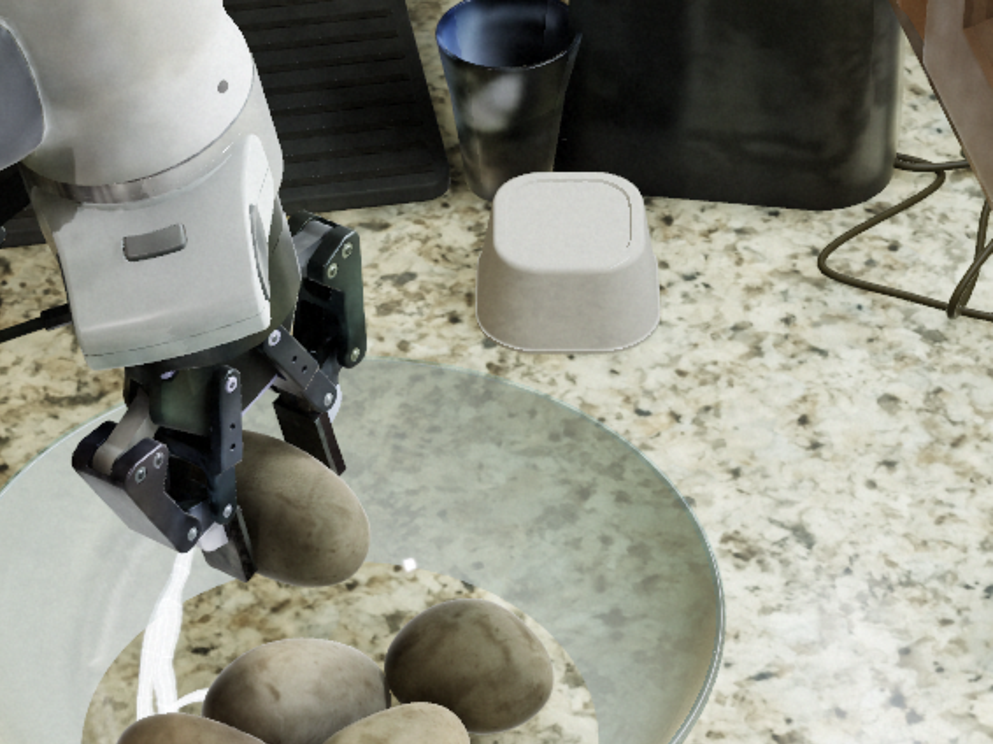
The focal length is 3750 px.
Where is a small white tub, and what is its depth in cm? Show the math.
Location: (583, 255)
Opposite edges: (477, 263), (657, 263)
Size in the image = 657 − 477 = 180 px
Real size ≈ 8.2 cm
Depth = focal length × real size ÷ size in the image = 3750 × 8.2 ÷ 180 = 170.8 cm
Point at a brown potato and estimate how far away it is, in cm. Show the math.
Location: (332, 544)
Opposite edges: (302, 451), (302, 587)
Size in the image = 587 − 451 = 136 px
Real size ≈ 5.2 cm
Depth = focal length × real size ÷ size in the image = 3750 × 5.2 ÷ 136 = 143.4 cm
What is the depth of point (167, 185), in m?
1.249
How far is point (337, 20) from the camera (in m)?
1.873
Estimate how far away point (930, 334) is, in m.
1.686
